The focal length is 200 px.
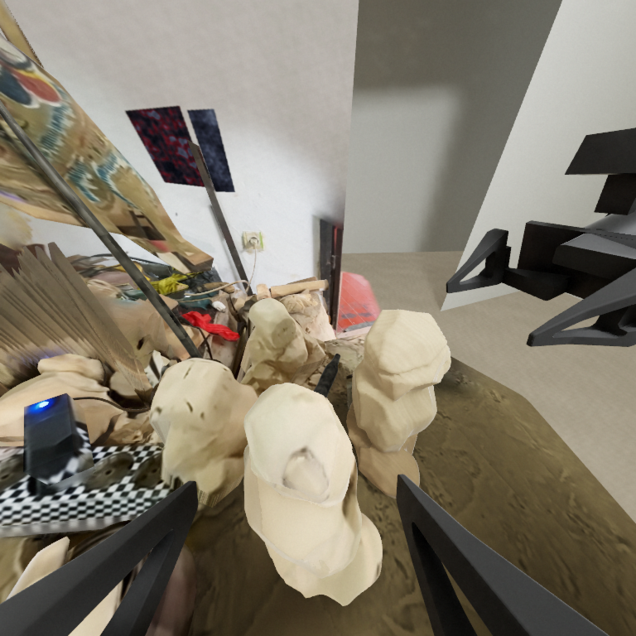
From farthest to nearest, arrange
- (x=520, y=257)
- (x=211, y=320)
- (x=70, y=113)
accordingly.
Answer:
(x=211, y=320)
(x=520, y=257)
(x=70, y=113)

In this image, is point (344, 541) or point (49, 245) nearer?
point (344, 541)

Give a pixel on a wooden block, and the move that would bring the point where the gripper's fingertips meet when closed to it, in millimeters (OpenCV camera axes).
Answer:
(280, 291), offset (-133, -175, 681)

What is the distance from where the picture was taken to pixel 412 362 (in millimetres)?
149

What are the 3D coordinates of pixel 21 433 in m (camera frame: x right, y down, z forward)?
(-0.354, 0.138, 0.243)

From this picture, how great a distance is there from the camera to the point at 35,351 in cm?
34.8

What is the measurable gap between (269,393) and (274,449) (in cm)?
3.3

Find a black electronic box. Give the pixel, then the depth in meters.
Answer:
(60, 452), 0.168 meters

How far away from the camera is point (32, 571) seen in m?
0.116

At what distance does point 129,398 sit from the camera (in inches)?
13.59

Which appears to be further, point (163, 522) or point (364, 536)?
point (364, 536)

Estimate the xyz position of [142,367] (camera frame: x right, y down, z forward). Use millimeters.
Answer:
(-364, 102, 424)

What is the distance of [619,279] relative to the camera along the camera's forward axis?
0.142 metres

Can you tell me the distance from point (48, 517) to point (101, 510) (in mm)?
40

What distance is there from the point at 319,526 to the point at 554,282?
0.960ft

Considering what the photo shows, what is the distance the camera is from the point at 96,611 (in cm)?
10.5

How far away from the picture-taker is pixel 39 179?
0.474 ft

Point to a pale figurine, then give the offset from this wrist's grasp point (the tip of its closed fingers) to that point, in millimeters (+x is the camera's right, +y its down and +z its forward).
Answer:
(333, 546), offset (18, 52, 23)

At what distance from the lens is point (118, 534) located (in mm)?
60

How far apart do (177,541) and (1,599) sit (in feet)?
0.828
